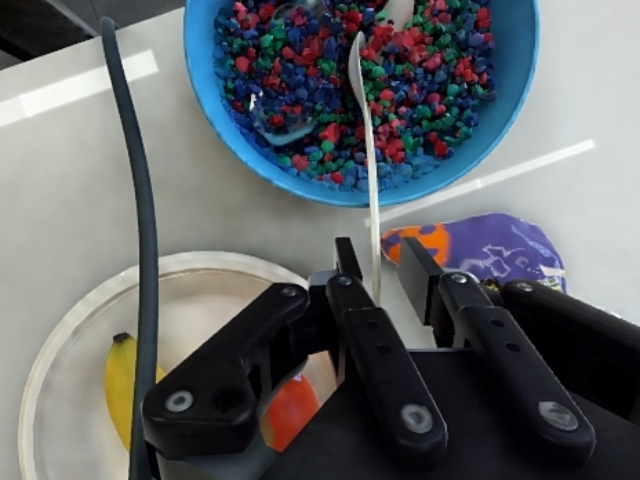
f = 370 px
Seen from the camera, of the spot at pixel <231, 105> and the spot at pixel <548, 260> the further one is the spot at pixel <548, 260>.
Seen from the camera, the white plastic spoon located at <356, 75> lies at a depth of 180 mm.
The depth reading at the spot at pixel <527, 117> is 252 mm.
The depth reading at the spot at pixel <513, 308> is 120 mm.
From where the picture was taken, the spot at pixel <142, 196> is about 176 mm away.
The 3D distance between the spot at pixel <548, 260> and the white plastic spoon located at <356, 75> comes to 159 mm.
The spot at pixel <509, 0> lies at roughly 190 mm from the camera.
